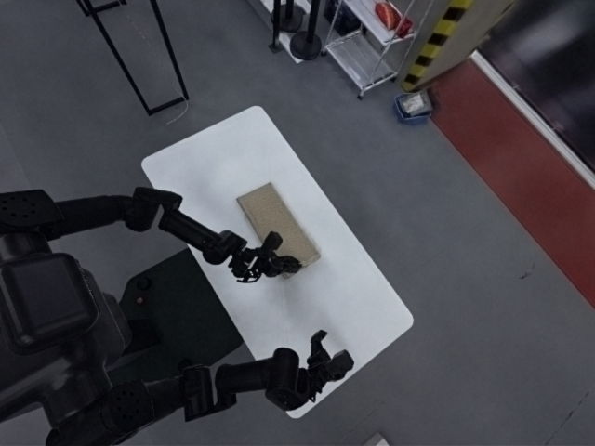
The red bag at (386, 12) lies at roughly 2.05 m from the camera.
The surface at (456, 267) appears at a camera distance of 2.09 m.
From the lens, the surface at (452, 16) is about 1.88 m away.
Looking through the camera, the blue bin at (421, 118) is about 2.38 m away.
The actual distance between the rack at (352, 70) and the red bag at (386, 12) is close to 0.46 m.
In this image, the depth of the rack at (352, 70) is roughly 2.42 m.
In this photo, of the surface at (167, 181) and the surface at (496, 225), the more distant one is the surface at (496, 225).
